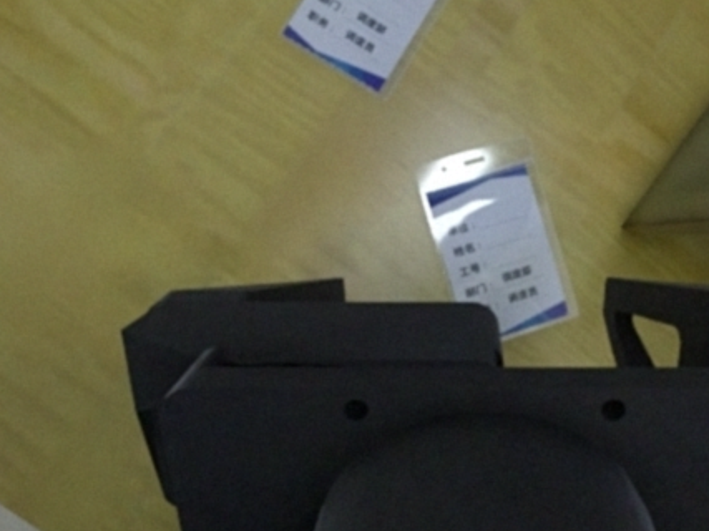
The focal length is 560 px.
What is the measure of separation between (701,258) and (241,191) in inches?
11.55

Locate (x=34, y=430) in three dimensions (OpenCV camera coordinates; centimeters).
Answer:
(-16.7, 8.8, 36.1)

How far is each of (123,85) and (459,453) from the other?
334 mm

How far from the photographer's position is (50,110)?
1.162 feet

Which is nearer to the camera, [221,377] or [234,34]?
[221,377]

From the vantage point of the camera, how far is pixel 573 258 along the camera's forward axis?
0.333 m

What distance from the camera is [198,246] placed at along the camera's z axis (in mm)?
351

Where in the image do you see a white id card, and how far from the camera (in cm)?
(513, 246), 33.3 cm

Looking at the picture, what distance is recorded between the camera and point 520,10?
33.0cm

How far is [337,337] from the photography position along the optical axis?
0.107 m

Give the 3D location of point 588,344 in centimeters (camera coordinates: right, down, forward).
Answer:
(15.2, 4.9, 33.5)

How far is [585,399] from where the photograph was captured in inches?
3.23

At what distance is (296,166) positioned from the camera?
345 mm

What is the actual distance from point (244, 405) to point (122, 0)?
1.086 ft

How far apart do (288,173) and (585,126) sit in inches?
7.41

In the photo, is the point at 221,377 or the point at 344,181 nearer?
the point at 221,377

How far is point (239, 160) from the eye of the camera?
1.138 feet
